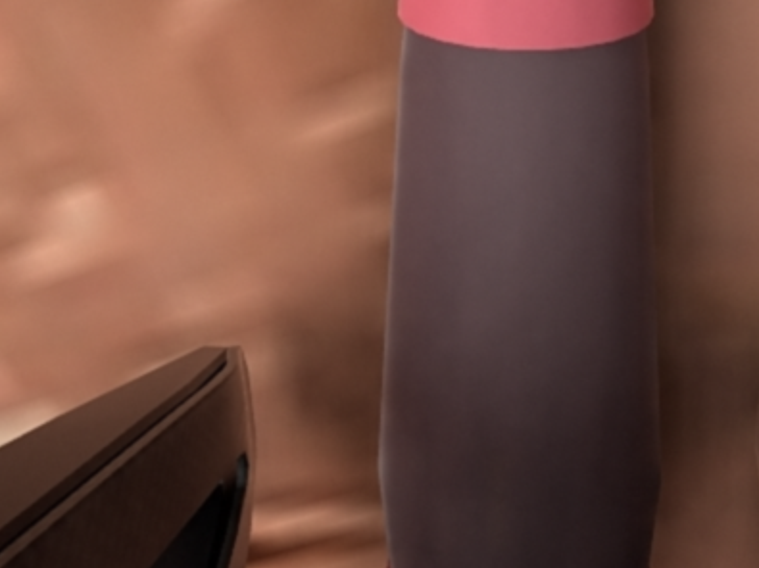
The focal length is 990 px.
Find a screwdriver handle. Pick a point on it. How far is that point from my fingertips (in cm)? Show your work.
Where the fingertips would meet: at (512, 411), depth ≈ 10.3 cm
Screwdriver handle: at (563, 492), depth ≈ 8.3 cm
Forward = object depth - fingertip depth = 8.3 - 10.3 = -2.0 cm
Right of the fingertips ≈ 0.4 cm
Down from the fingertips ≈ 0.3 cm
Distance = sqrt(forward^2 + right^2 + down^2) = sqrt((-2.0)^2 + 0.4^2 + 0.3^2) = 2.1 cm
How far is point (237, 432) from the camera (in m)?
0.090
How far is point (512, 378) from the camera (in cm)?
7.9
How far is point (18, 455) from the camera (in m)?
0.066
